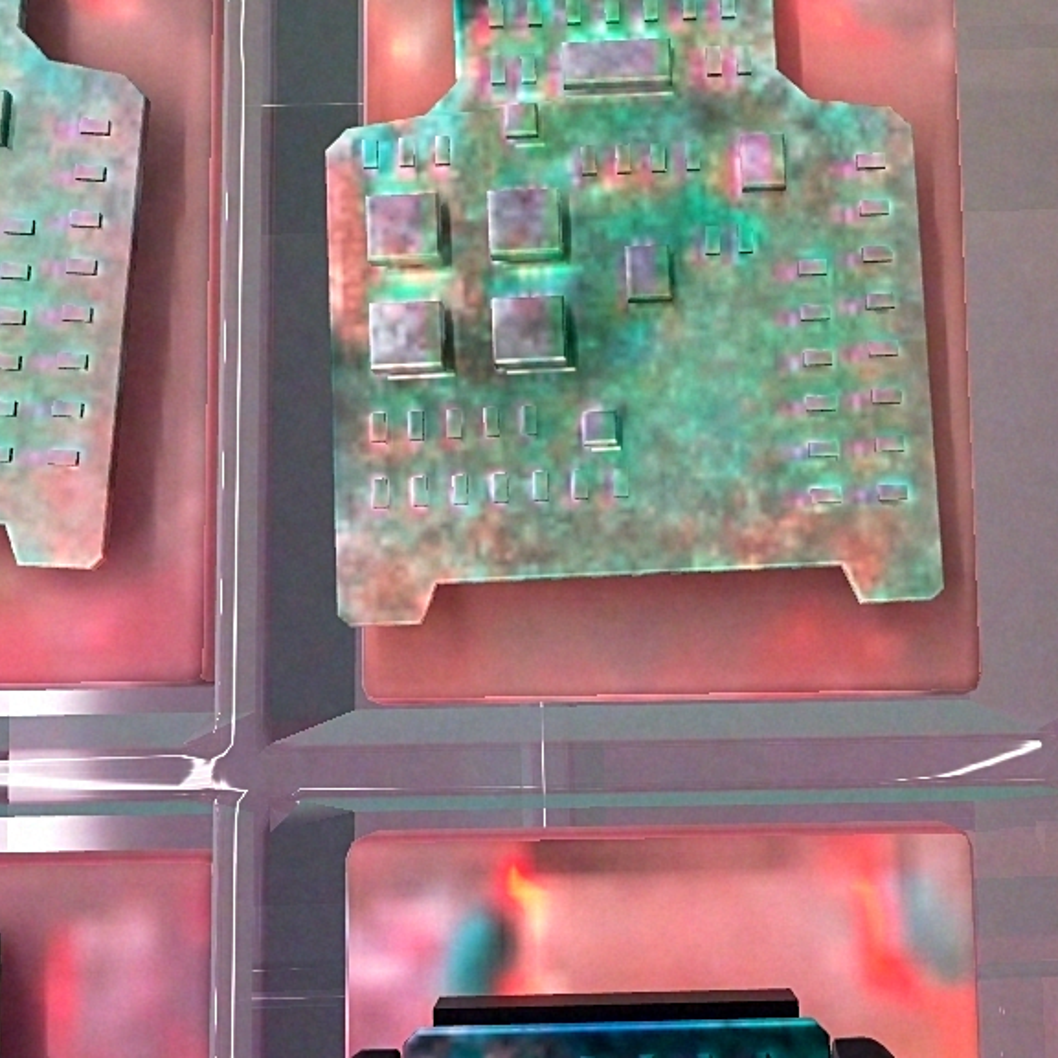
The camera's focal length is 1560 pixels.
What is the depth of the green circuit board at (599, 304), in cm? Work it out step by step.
Real size ≈ 5.4 cm
Endpoints: (330, 317), (923, 289)
Size in pixels = √((923 - 330)² + (317 - 289)²) = 594 px
Distance from the camera = focal length × real size / size in pixels = 1560 × 5.4 / 594 = 14.2 cm
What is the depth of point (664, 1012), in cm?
11.0
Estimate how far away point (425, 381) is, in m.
0.14
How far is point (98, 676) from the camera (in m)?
0.14
